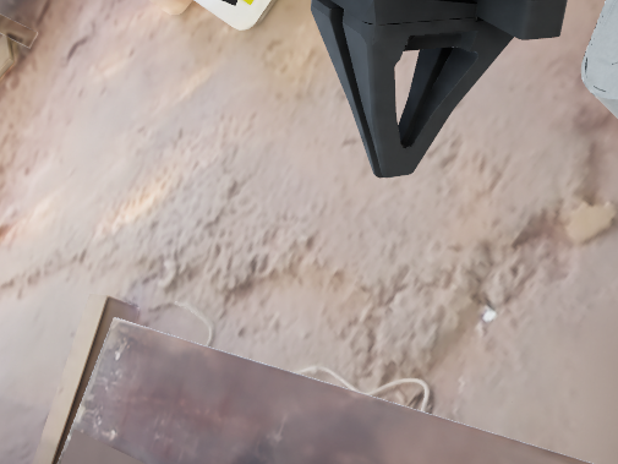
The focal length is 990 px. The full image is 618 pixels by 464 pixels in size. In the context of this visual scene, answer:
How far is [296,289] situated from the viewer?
1675 mm

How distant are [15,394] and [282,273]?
802 mm

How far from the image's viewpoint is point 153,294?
6.370 ft

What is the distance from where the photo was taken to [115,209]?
213.2 centimetres

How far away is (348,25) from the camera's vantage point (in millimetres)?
357

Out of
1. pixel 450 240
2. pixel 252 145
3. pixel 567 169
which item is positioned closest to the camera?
pixel 567 169

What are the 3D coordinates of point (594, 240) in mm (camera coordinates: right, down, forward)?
(380, 11, 1330)

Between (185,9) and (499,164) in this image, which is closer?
(499,164)

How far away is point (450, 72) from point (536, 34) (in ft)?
0.171

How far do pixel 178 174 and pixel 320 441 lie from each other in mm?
1511

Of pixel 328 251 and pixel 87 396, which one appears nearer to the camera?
pixel 87 396

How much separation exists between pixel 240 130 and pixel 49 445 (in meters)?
0.692

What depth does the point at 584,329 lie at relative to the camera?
1.298m

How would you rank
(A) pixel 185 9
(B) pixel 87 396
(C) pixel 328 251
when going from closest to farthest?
(B) pixel 87 396
(C) pixel 328 251
(A) pixel 185 9

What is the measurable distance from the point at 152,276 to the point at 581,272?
36.45 inches

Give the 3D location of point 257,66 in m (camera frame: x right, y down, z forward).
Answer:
(-0.101, -0.326, 1.940)

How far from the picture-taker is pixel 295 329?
165.0 centimetres

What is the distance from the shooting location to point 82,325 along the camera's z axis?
1.918 m

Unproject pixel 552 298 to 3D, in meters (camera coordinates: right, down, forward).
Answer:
(0.328, 0.089, 1.345)

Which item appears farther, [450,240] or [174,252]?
[174,252]

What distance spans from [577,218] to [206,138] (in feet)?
2.845

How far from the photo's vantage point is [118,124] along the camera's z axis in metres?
2.267

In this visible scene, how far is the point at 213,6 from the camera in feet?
6.254
